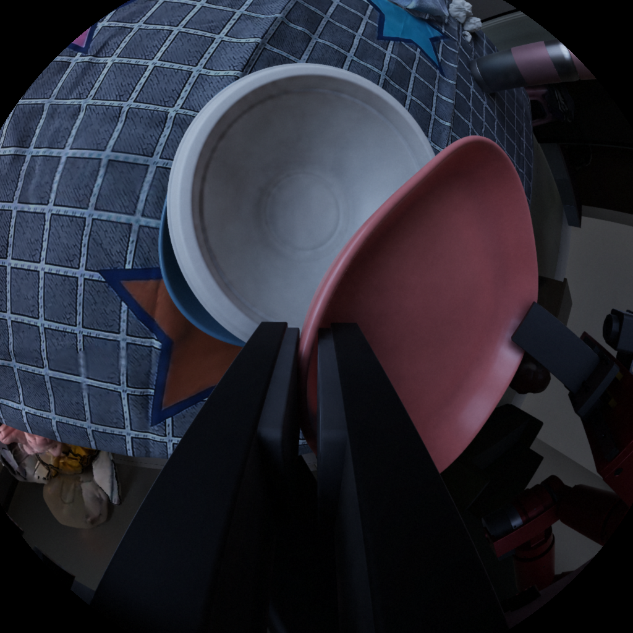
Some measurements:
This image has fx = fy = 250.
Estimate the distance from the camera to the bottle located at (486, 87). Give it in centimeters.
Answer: 22.0
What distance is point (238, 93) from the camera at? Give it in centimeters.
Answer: 6.3
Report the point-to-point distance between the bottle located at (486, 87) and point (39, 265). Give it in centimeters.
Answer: 60.0
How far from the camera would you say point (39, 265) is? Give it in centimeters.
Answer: 10.5
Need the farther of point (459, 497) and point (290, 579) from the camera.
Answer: point (459, 497)
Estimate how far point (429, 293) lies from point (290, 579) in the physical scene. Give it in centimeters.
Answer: 33.1
